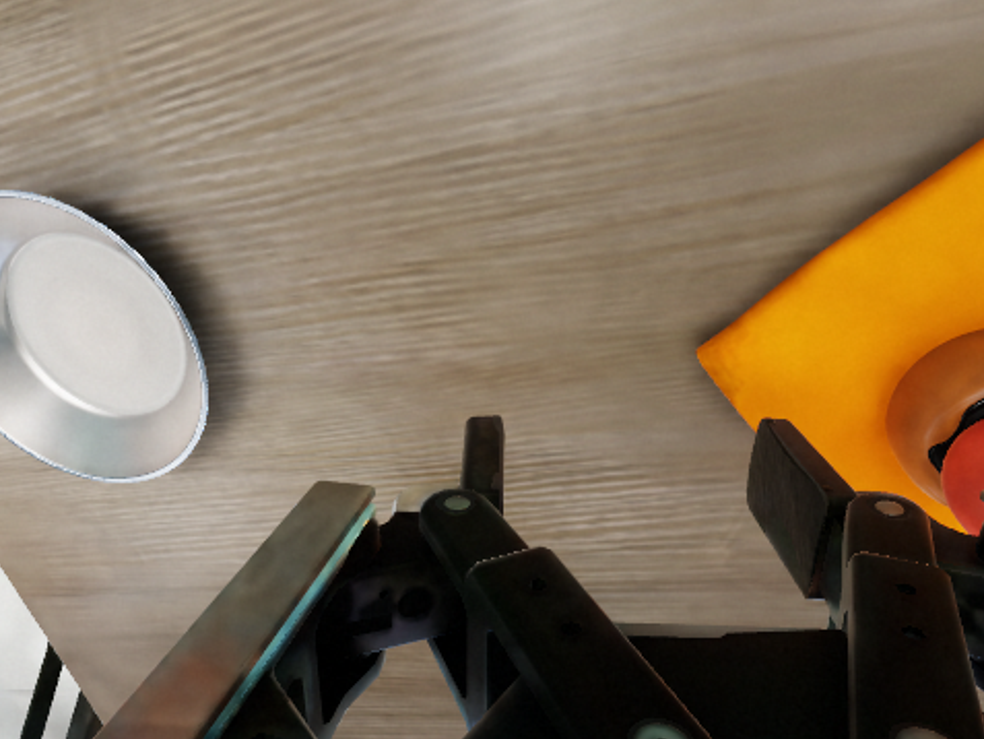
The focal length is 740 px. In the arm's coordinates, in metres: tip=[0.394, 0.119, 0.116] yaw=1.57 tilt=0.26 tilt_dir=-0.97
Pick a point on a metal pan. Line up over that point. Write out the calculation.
Metal pan: at (69, 310)
Where the gripper would land: (645, 282)
Error right in the image ≈ -0.251 m
Error up in the image ≈ -0.035 m
Image right, in the arm's axes = (cos(yaw), sin(yaw)) = (cos(1.57), sin(1.57)) = (0.001, 1.000)
Image up, in the arm's axes = (-sin(yaw), cos(yaw)) = (-1.000, 0.001)
Move = error right * image right + error up * image up = -0.251 * (0.001, 1.000) + (-0.035) * (-1.000, 0.001) = (0.035, -0.251) m
New position = tip + move = (0.394, 0.119) + (0.035, -0.251) = (0.429, -0.132) m
Distance to move = sqrt(0.035^2 + (-0.251)^2) = 0.253 m
Already lined up (within 0.02 m)? 0.253 >= 0.02, so no
